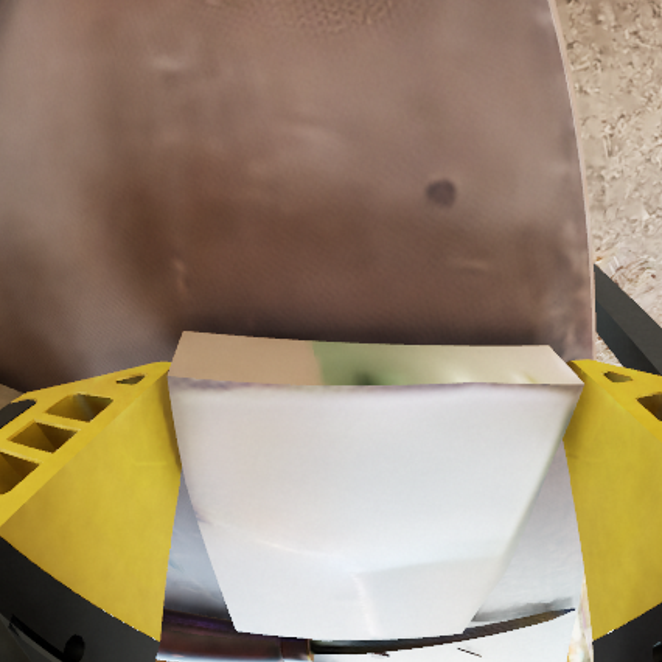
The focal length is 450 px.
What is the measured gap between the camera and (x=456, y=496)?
9.8 cm

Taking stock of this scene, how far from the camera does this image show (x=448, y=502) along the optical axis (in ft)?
0.324

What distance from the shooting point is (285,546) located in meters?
0.109

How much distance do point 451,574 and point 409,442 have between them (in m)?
0.059

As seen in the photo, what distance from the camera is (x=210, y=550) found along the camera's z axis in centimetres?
11.3

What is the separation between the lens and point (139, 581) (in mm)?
78

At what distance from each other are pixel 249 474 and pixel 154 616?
1.60 inches

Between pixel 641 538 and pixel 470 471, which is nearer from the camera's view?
pixel 641 538

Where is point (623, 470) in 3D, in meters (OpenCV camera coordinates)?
(0.051, 0.028, 0.067)

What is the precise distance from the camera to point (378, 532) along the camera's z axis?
10.4 centimetres

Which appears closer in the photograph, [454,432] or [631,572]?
[631,572]

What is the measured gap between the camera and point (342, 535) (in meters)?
0.105

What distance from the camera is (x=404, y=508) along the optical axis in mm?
100

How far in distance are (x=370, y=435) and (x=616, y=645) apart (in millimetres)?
69

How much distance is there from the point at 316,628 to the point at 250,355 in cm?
11.3

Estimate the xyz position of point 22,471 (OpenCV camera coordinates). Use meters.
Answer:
(-0.053, 0.026, 0.063)

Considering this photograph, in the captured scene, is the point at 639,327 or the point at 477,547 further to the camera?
the point at 639,327
